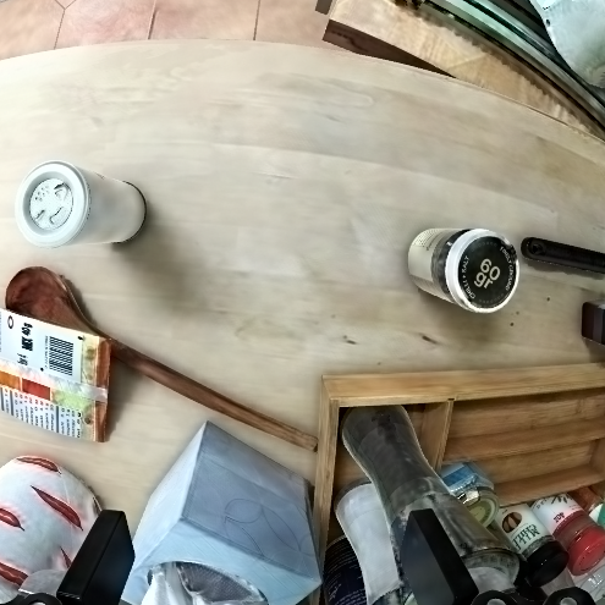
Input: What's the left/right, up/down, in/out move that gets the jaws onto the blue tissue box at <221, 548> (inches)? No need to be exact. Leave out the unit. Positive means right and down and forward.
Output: (-1, 4, 3)
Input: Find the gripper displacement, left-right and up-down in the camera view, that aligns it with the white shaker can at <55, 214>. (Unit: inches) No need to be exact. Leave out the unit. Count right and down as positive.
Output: (-5, -4)
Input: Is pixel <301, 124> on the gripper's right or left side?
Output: right
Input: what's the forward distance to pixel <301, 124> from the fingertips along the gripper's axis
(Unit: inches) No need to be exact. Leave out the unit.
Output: 8
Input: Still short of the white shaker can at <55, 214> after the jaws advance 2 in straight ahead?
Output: yes
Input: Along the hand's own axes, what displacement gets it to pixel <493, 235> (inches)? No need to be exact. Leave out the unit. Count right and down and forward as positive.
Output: (6, -4, 5)
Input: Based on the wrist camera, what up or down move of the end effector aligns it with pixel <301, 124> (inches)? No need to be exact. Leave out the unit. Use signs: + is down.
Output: -7
